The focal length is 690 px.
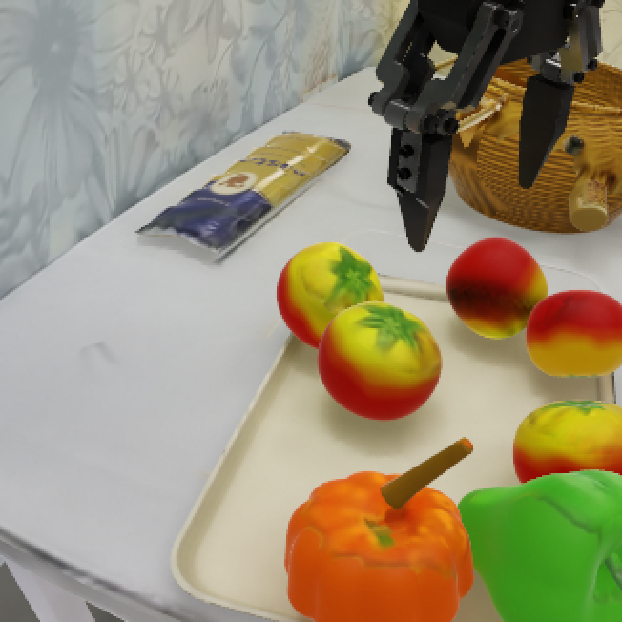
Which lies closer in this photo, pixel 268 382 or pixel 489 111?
pixel 268 382

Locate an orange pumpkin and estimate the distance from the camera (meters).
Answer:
(388, 544), 0.265 meters

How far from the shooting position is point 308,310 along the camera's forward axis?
430 mm

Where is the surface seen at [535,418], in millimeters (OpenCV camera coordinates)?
(113, 56, 334)

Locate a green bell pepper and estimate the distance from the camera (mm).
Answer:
[550, 582], 239 mm

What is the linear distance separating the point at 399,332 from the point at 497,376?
9.7 cm

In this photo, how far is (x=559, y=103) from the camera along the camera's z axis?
0.304 metres

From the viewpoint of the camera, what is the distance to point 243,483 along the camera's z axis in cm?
36.9

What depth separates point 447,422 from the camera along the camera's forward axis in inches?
16.02

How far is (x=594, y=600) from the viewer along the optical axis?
0.251m

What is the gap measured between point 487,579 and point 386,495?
58 millimetres

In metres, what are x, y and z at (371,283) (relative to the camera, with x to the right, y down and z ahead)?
(0.039, -0.018, 0.449)

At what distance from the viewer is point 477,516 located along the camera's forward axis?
298 millimetres

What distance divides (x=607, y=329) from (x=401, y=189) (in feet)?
0.635

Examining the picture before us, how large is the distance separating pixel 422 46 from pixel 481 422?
0.788 feet

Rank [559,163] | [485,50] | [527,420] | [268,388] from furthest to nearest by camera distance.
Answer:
1. [559,163]
2. [268,388]
3. [527,420]
4. [485,50]

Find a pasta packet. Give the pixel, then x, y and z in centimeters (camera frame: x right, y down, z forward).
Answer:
(254,180), at (-5.6, -12.5, 65.7)

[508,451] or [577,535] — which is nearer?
[577,535]

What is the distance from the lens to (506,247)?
0.446 meters

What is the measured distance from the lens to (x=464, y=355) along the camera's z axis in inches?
18.19

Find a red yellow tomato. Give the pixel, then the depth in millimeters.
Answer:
[502, 279], 435 millimeters
